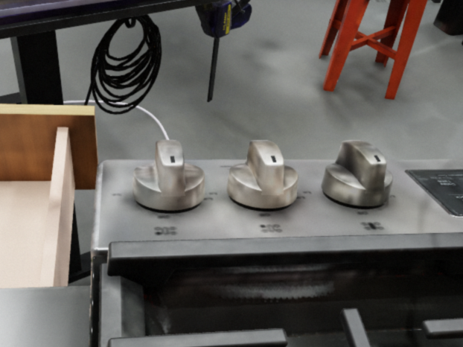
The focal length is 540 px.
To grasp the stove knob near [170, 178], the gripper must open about 48 millimeters.
